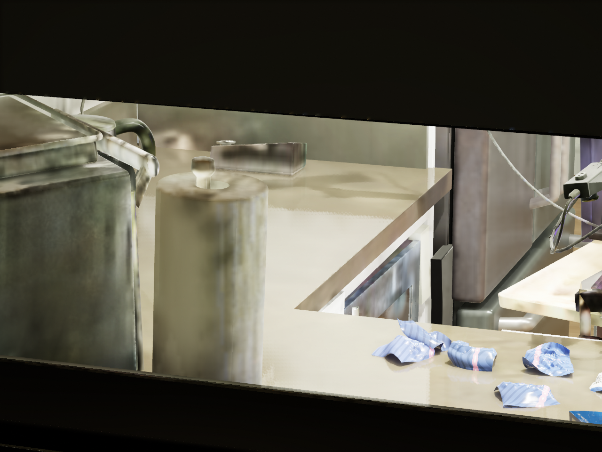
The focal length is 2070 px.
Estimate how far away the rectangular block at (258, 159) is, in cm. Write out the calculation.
Actual span ≈ 5.5 cm
Edge pixels: (258, 143), (258, 172)
Span in pixels = 172 − 143 = 29 px
Distance from the camera = focal length × actual span ÷ span in pixels = 2070 × 5.5 ÷ 29 = 392.6 cm
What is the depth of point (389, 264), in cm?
364.4
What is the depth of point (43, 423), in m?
2.454
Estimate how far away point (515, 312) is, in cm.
415.9
